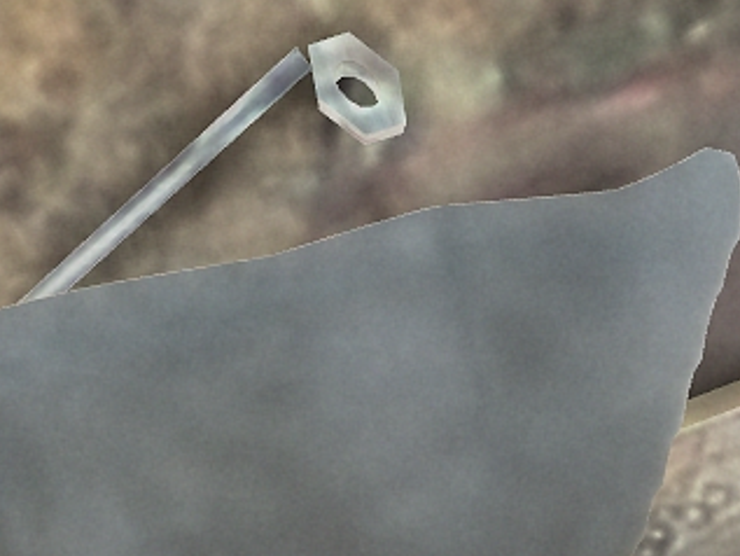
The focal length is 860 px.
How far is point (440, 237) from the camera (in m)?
0.072
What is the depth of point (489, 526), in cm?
8.0
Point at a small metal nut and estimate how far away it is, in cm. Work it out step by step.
Pixel: (353, 61)
Endpoints: (348, 33), (368, 144)
Span in pixels = √((368 − 348)² + (144 − 33)²) = 113 px
Actual span ≈ 2.3 cm
Distance = focal length × actual span ÷ span in pixels = 860 × 2.3 ÷ 113 = 17.5 cm
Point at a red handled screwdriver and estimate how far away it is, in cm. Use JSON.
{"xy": [204, 153], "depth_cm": 18.9}
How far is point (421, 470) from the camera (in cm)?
7.7
